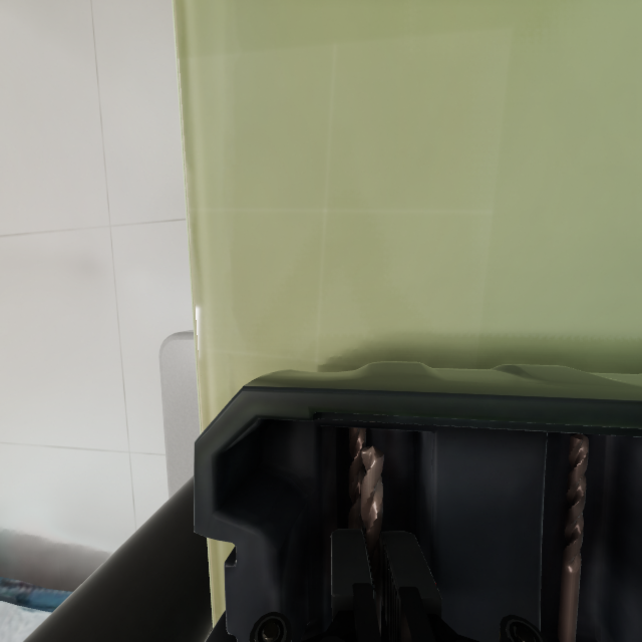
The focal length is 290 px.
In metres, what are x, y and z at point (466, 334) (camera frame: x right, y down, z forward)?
(0.050, 0.005, 0.098)

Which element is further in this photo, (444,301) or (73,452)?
(73,452)

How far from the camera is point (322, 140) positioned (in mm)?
101

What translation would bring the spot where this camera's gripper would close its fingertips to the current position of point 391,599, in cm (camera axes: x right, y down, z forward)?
(0.2, -0.2, -2.0)

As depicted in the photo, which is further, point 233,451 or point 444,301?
point 444,301

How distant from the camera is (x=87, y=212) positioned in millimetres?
987

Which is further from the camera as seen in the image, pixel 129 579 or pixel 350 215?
pixel 129 579

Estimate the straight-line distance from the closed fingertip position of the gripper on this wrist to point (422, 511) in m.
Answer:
0.018

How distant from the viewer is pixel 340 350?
0.347 feet

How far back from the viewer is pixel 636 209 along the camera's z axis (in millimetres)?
87

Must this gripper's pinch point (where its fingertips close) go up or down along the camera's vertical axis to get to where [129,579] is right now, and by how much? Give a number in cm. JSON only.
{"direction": "down", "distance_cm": 16.6}

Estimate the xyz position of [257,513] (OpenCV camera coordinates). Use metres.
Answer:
(-0.015, 0.046, 0.068)

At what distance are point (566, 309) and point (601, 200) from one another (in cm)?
3.5

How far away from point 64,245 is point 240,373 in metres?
1.291

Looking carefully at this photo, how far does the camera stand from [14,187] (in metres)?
1.034

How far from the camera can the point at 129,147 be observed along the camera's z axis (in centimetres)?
94.2

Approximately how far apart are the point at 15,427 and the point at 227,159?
1.606 m

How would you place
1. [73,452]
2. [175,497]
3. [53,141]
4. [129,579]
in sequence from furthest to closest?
[73,452]
[53,141]
[175,497]
[129,579]

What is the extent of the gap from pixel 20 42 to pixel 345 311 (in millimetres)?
1672

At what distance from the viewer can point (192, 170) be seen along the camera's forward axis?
0.364ft

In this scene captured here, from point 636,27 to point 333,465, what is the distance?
0.158 metres

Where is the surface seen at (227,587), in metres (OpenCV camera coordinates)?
(-0.022, 0.062, 0.066)

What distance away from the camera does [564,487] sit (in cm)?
8.3

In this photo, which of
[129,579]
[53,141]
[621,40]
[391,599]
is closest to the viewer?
[391,599]

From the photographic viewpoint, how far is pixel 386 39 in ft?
0.313

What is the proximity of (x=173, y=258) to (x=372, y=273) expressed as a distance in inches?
39.38

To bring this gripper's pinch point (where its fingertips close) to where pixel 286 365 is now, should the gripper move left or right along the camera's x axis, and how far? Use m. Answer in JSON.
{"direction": "left", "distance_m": 0.027}
